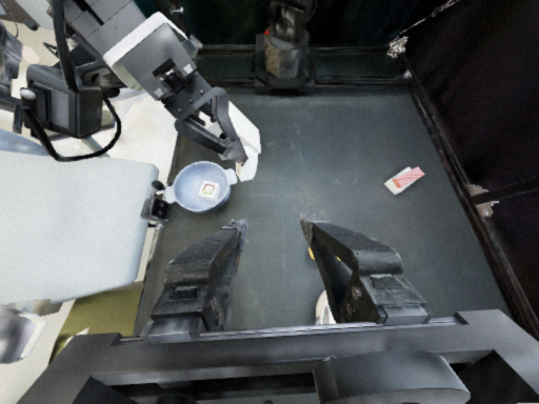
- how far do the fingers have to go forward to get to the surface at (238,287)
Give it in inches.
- 3.0 in
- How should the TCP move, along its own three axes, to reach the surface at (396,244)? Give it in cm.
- Right by 29.2 cm / down by 17.8 cm / forward by 13.0 cm
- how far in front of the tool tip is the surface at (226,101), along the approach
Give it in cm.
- 5.1 cm
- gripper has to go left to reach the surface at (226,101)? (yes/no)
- Yes
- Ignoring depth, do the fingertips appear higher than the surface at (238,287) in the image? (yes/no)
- Yes
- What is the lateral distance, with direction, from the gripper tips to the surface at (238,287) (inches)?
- Left by 2.6 in
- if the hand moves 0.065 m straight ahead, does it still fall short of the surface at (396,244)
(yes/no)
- Yes
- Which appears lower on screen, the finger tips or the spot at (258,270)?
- The spot at (258,270)
